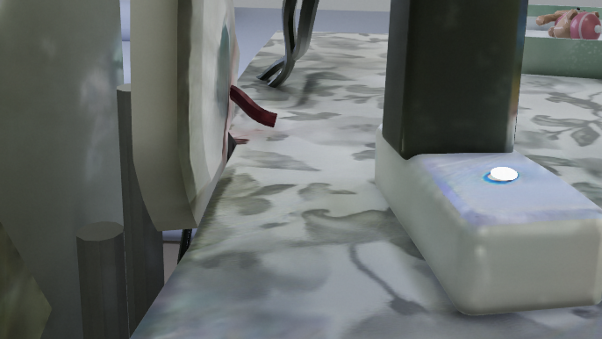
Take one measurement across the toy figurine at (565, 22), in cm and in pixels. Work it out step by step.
Physical size ≈ 6.8 cm
Edges: (535, 21), (600, 24)
Apparent size = √((600 - 535)² + (24 - 21)²) = 65 px
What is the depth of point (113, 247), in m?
0.350
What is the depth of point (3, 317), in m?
0.270
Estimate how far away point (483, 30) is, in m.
0.254
